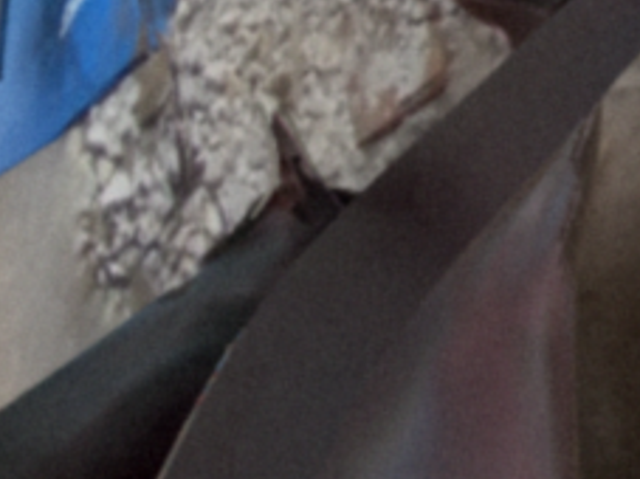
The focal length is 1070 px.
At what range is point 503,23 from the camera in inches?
14.51

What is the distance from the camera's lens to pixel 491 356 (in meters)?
0.246

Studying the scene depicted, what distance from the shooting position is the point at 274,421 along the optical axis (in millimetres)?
101

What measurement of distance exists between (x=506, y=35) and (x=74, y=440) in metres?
0.219

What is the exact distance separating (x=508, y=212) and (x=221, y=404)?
0.175 meters

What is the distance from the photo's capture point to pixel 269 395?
102mm

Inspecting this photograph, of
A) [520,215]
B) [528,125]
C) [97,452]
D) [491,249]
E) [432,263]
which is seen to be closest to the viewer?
[432,263]

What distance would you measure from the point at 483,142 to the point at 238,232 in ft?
1.222

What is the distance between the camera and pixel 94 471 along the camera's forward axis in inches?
15.69

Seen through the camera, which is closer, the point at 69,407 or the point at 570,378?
the point at 570,378

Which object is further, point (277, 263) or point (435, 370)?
point (277, 263)

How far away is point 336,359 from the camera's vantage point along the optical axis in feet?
0.350

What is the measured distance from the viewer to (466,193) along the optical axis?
12.7 cm

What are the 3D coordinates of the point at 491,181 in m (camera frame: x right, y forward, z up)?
(0.020, 0.131, 0.007)

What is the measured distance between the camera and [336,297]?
111 mm

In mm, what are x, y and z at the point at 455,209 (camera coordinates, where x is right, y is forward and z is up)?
(15, 125, 3)

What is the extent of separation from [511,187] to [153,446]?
300 millimetres

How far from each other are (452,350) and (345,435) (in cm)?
4.8

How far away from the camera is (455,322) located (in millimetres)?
233

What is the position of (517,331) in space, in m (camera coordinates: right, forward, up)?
(0.047, 0.262, -0.022)

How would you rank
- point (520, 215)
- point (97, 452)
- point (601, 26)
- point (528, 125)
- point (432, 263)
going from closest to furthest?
point (432, 263), point (528, 125), point (601, 26), point (520, 215), point (97, 452)

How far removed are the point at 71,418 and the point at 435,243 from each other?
0.334m

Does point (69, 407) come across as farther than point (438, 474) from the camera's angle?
Yes
